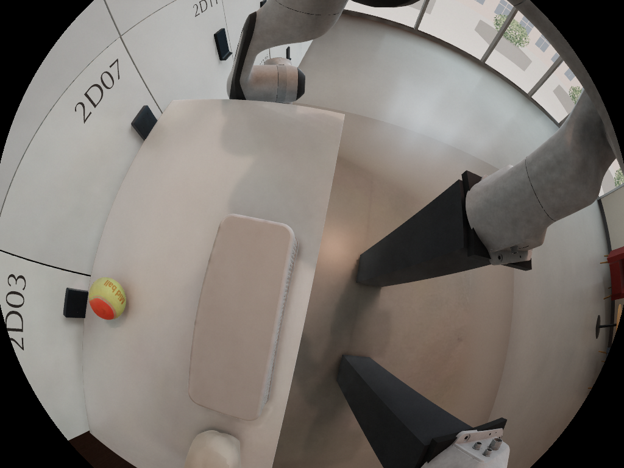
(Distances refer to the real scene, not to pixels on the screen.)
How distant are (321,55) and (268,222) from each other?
7.095ft

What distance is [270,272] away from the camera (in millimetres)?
224

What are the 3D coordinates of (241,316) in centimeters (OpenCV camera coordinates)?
(-7.3, 8.5, 20.9)

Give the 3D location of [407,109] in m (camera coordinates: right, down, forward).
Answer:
(0.758, -0.980, 1.438)

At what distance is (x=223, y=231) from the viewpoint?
0.233 m

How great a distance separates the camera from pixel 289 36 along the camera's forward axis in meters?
0.234

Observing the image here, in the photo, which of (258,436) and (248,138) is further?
(248,138)

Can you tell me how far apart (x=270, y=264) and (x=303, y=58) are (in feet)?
6.939

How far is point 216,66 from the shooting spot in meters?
0.497

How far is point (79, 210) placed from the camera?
0.725 ft

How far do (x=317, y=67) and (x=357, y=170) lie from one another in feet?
3.711

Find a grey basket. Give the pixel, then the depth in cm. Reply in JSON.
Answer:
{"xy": [239, 370], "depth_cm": 19.2}

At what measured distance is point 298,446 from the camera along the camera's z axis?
768 mm

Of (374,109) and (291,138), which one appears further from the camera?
(374,109)

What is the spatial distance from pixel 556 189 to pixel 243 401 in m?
0.451

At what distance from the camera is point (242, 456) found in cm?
19.9

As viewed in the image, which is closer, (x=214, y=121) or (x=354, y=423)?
(x=214, y=121)

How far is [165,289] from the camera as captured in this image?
267mm

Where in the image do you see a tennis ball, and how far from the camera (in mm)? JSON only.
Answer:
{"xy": [100, 300], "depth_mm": 194}
